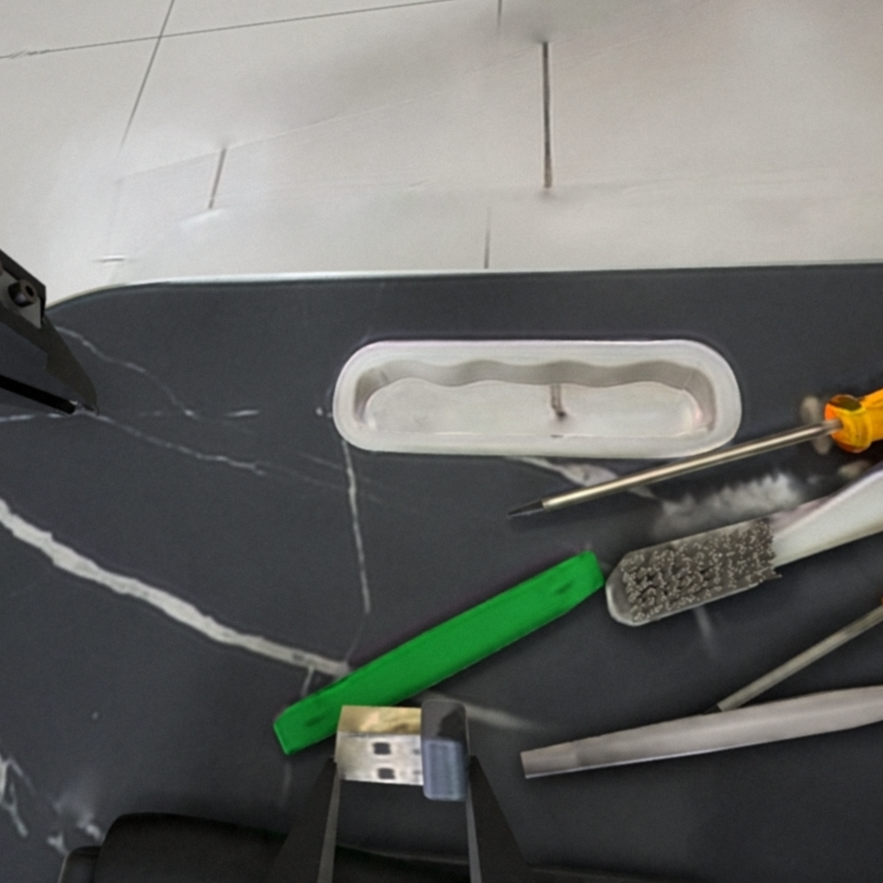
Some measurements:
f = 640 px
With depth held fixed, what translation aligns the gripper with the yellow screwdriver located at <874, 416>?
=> 11.1cm right and 4.1cm up
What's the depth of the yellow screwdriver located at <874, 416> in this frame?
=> 15.1cm
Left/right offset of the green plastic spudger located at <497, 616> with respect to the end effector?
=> 2.3cm right
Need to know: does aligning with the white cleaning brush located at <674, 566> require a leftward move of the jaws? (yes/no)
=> No
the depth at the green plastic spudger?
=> 15.8cm
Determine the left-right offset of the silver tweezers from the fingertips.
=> 6.5cm right
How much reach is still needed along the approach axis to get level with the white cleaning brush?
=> 5.1cm
